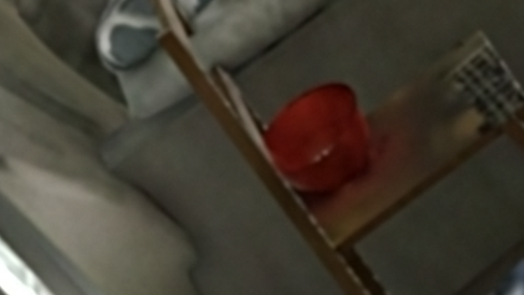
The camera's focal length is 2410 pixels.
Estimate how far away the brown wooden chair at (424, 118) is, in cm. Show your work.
Real span ~ 38.1 cm
Endpoints: (301, 235), (495, 53)
Span in pixels = sqrt((495 - 301)**2 + (235 - 53)**2) = 266 px
Distance from the camera = focal length * real span / span in pixels = 2410 * 38.1 / 266 = 345.2 cm
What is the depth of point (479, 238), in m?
3.69
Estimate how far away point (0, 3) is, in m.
4.06
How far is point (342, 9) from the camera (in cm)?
351.8
